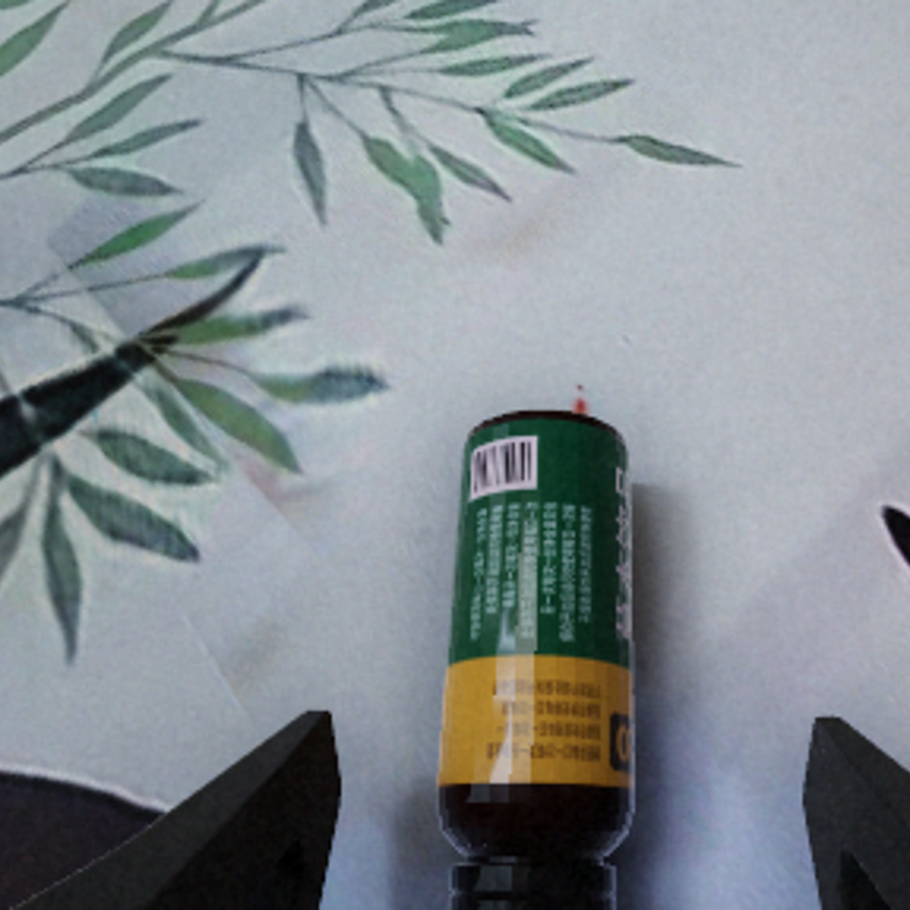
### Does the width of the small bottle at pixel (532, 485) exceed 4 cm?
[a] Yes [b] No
[b]

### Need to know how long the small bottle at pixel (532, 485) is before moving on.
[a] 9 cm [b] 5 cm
[b]

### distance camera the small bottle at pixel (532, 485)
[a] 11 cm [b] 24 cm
[a]

